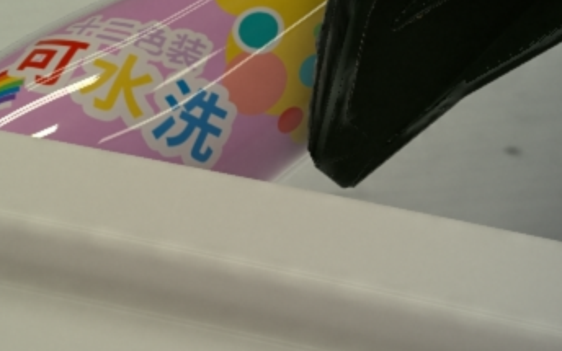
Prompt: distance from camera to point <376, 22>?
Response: 49.9 cm

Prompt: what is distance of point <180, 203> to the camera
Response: 29.3 cm

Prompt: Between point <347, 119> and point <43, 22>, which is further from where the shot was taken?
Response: point <43, 22>

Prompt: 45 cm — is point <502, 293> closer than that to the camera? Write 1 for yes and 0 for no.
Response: 1

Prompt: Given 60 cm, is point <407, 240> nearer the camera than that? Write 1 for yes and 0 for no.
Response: 1

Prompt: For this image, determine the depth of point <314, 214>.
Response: 28.9 cm

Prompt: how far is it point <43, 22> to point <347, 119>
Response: 20.4 cm

